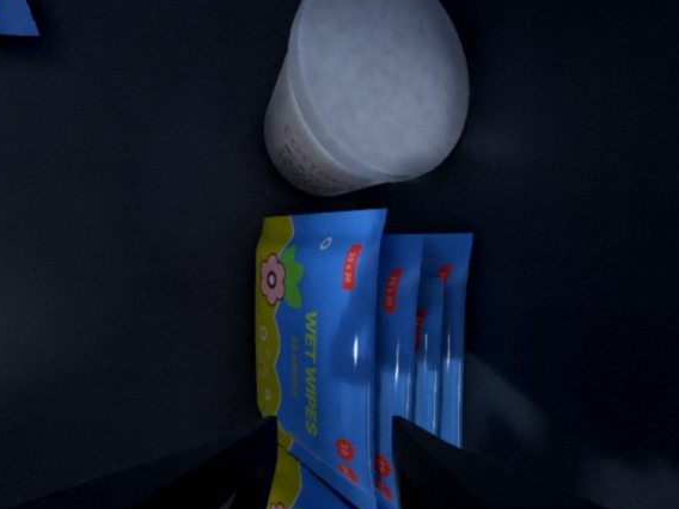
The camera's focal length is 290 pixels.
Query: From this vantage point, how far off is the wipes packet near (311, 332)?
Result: 0.128 m.
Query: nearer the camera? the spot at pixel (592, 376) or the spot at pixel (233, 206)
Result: The spot at pixel (592, 376).
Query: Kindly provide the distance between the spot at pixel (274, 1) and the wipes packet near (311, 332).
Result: 0.182 m.
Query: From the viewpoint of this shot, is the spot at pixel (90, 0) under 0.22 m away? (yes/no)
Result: Yes.
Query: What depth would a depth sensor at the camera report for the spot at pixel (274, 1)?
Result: 0.168 m.
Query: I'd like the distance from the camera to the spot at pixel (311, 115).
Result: 0.097 m.
